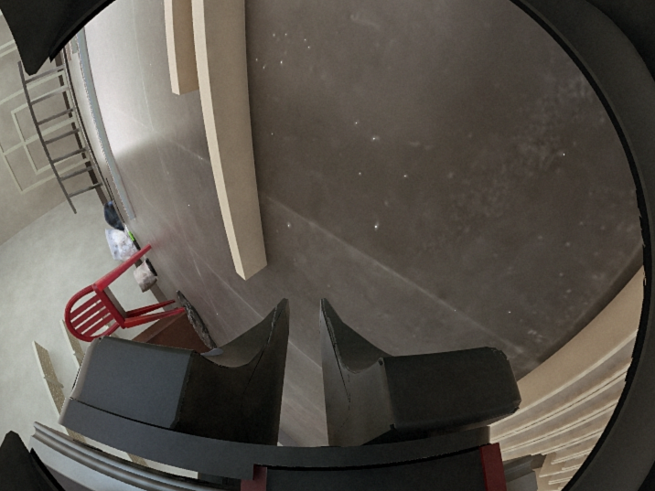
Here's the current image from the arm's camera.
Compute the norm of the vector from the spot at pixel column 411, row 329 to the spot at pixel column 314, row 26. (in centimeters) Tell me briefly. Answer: That's roughly 24.5 cm.
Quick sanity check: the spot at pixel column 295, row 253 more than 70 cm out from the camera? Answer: No.
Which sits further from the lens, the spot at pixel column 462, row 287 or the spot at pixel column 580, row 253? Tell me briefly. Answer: It would be the spot at pixel column 462, row 287.
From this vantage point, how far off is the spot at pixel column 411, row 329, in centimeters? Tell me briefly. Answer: Estimated at 24.1 cm.
